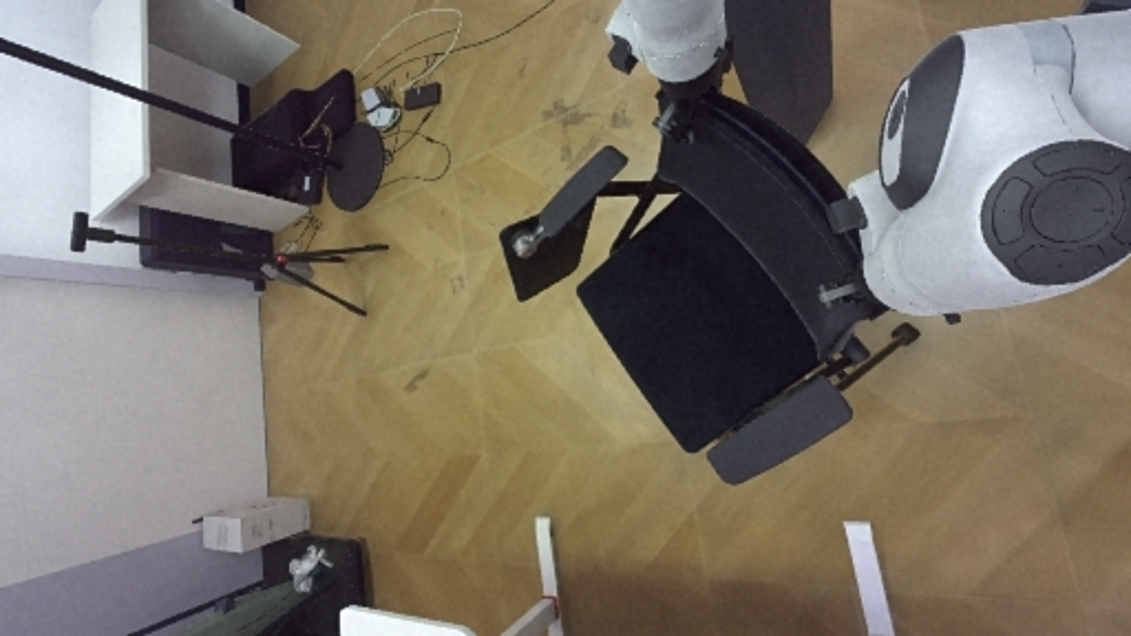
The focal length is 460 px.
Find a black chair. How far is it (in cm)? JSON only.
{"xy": [692, 321], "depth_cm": 95.2}
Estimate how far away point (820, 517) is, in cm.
123.2
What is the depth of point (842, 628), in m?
1.194
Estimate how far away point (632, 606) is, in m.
1.484
